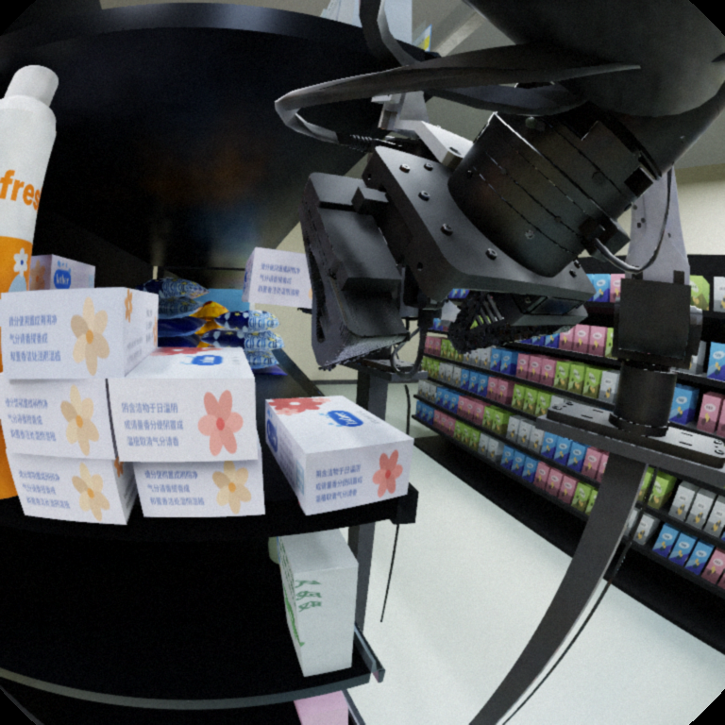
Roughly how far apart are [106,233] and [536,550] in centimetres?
226.6

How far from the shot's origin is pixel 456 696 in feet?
2.345

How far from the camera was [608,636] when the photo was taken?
817mm

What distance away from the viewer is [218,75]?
0.147 m

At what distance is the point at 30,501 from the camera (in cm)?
9.2

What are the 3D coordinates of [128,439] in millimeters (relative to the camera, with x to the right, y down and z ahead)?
(-93, 30, 109)

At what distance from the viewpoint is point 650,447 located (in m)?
0.214

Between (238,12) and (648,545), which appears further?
(648,545)

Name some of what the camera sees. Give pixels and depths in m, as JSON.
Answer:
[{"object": "blue bag", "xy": [227, 339], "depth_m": 0.438}, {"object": "soap box", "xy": [101, 490], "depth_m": 0.108}]

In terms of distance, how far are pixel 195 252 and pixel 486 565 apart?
6.145 ft

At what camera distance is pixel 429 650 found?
3.089 ft

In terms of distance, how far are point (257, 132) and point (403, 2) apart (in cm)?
16.3

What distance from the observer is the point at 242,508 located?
141mm

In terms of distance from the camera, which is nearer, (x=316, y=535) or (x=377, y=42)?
(x=377, y=42)

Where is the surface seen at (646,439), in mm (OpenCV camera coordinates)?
(253, 69, 219)

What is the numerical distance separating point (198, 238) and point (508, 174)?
0.738 m

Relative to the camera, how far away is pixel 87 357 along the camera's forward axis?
9.8cm

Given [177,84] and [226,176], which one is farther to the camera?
[226,176]
